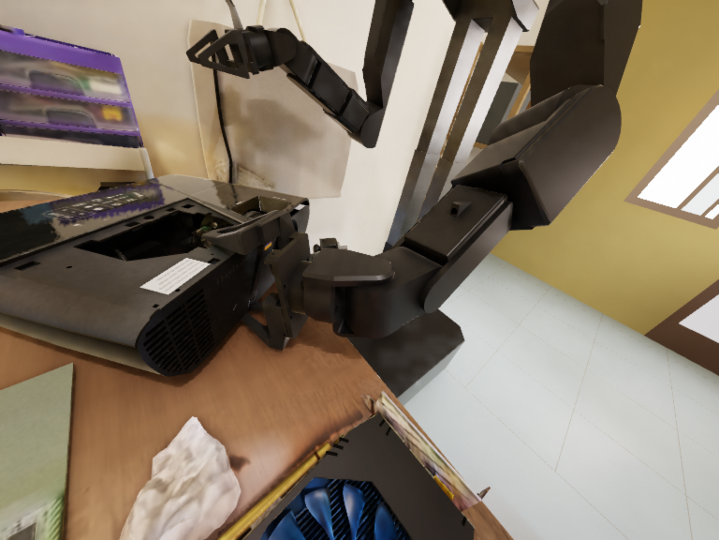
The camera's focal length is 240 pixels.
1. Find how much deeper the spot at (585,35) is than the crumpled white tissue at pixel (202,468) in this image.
About 0.112 m.
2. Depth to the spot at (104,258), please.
About 0.201 m.
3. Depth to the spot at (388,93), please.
About 0.695 m.
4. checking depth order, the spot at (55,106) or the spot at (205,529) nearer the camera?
The spot at (205,529).
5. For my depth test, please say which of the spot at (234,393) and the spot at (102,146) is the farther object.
The spot at (102,146).
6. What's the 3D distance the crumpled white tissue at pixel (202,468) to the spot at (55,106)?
About 0.663 m.
